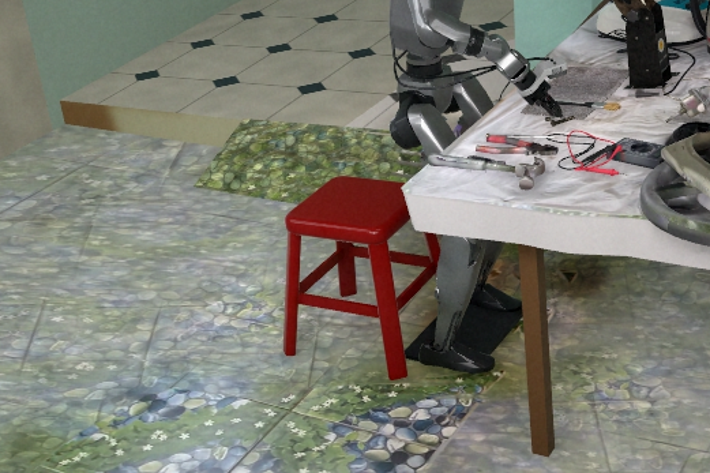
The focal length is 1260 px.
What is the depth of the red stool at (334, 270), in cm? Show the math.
True size: about 36.7 cm
Endpoints: (286, 263), (423, 285)
Size in pixels = sqrt((423 - 286)^2 + (285 - 263)^2) = 139 px
Distance = focal length * true size / size in pixels = 1260 * 36.7 / 139 = 332.7 cm
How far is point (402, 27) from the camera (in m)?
2.987
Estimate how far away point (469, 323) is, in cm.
342.4
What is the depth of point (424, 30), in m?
2.748
